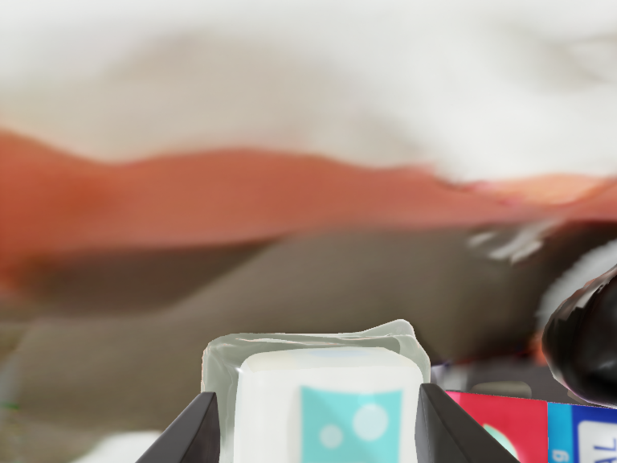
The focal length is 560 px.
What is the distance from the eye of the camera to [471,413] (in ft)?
0.612

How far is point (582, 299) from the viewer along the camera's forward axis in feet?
0.547

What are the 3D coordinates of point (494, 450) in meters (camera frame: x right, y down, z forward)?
(0.026, 0.031, 0.079)

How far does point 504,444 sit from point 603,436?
0.030 m

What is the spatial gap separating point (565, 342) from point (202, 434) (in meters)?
0.115

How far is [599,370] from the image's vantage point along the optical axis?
15.3cm

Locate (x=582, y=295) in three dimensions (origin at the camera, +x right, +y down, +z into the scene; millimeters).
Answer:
(83, 19, 169)

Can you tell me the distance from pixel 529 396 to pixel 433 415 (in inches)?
4.77

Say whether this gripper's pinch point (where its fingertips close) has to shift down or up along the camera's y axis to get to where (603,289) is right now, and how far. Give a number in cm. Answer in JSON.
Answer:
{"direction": "up", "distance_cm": 1.9}

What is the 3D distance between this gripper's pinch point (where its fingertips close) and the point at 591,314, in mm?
93

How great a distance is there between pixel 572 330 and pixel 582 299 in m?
0.011

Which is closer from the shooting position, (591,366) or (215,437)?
(215,437)

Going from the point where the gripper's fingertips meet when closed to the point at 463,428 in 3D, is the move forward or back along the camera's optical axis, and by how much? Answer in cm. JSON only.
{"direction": "back", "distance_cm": 2.5}

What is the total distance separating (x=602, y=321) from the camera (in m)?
0.156

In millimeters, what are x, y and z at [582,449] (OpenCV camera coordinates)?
(85, 68, 174)

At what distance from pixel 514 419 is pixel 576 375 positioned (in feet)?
0.111

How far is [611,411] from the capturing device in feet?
0.574

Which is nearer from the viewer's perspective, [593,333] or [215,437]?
[215,437]

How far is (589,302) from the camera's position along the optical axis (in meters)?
0.161

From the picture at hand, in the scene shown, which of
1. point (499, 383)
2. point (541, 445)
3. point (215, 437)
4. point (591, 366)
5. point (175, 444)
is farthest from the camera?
point (499, 383)

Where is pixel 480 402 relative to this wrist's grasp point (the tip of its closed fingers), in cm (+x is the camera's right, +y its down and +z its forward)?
(5.5, 2.1, 7.6)

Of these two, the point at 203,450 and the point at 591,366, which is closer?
the point at 203,450

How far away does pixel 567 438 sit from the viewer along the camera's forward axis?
0.177 metres

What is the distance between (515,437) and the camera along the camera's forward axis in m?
0.180

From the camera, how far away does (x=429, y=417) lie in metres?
0.098

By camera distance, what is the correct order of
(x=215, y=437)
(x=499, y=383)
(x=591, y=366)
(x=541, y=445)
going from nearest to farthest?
1. (x=215, y=437)
2. (x=591, y=366)
3. (x=541, y=445)
4. (x=499, y=383)
